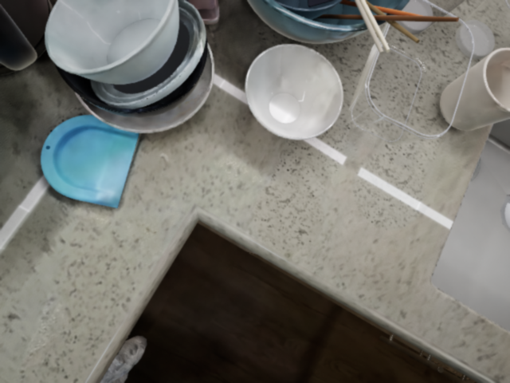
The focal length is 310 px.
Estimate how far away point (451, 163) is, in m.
0.491
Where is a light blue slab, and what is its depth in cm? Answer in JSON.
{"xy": [100, 159], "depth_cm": 39.6}
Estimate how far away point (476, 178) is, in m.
0.677
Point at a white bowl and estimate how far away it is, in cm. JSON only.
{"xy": [305, 96], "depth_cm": 45.0}
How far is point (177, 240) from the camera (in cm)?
40.4
